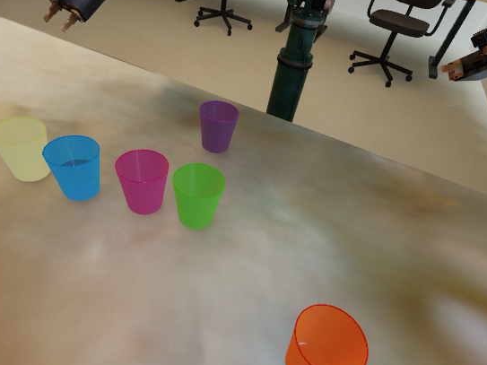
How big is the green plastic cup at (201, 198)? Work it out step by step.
Physical span ~ 10.1 cm
Opposite edges: (195, 163), (206, 225)
Span in the image = sqrt((206 - 195)**2 + (225 - 163)**2) = 63 px
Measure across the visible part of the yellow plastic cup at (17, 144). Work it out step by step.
Physical span ~ 10.2 cm
Opposite edges: (15, 117), (21, 180)
Span in the image = sqrt((21 - 15)**2 + (180 - 117)**2) = 63 px
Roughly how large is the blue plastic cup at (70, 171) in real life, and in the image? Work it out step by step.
Physical span ~ 10.3 cm
Opposite edges: (70, 135), (70, 199)
Span in the image = 199 - 135 = 64 px
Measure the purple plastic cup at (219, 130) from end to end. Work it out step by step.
Physical span ~ 10.5 cm
Opposite edges: (219, 101), (219, 153)
Span in the image = 153 - 101 = 52 px
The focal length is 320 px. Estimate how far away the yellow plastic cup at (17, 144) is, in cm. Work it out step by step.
Distance from the camera = focal length * physical span / span in the image = 320 * 10.2 / 63 = 51.8 cm
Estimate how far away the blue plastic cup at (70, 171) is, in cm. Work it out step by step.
Distance from the camera = focal length * physical span / span in the image = 320 * 10.3 / 64 = 51.5 cm
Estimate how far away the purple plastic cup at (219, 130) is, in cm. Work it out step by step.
Distance from the camera = focal length * physical span / span in the image = 320 * 10.5 / 52 = 64.6 cm
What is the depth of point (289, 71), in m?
1.27
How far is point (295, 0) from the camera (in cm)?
113.2
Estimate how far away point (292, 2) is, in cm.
114.5
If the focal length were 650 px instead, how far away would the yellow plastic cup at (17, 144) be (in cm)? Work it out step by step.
Distance from the camera = focal length * physical span / span in the image = 650 * 10.2 / 63 = 105.2 cm
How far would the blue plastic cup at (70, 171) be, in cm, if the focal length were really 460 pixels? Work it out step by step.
Distance from the camera = focal length * physical span / span in the image = 460 * 10.3 / 64 = 74.0 cm
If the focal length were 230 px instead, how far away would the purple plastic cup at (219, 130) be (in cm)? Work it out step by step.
Distance from the camera = focal length * physical span / span in the image = 230 * 10.5 / 52 = 46.4 cm
